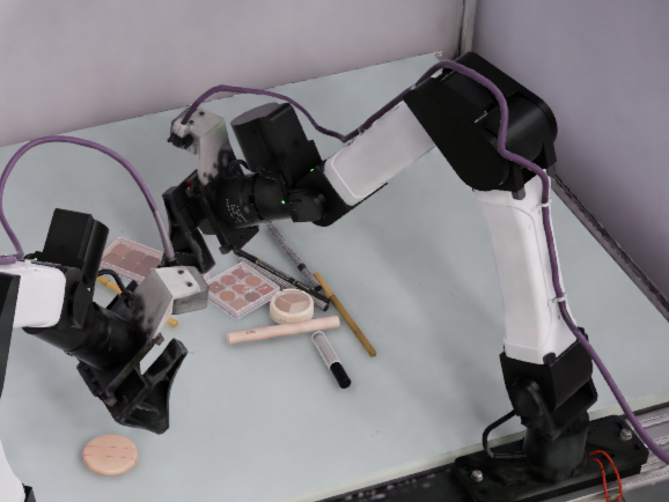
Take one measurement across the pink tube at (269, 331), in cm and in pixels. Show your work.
Actual size ≈ 8.6 cm
Opposite edges: (226, 339), (300, 327)
Apparent size = √((300 - 226)² + (339 - 327)²) = 75 px
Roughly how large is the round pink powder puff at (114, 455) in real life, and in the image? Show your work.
Actual size ≈ 5.8 cm
Opposite edges: (82, 455), (137, 455)
Apparent size = 137 - 82 = 55 px
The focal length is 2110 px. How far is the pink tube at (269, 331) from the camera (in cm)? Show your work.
Depth = focal length × actual size / apparent size = 2110 × 8.6 / 75 = 241.9 cm
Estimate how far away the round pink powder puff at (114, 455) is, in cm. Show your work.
Depth = focal length × actual size / apparent size = 2110 × 5.8 / 55 = 222.5 cm
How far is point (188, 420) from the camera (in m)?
2.269
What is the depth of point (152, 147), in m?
2.657
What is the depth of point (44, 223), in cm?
253.3
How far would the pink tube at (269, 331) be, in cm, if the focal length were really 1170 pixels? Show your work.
Depth = focal length × actual size / apparent size = 1170 × 8.6 / 75 = 134.2 cm
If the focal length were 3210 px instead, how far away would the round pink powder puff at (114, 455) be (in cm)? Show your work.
Depth = focal length × actual size / apparent size = 3210 × 5.8 / 55 = 338.5 cm
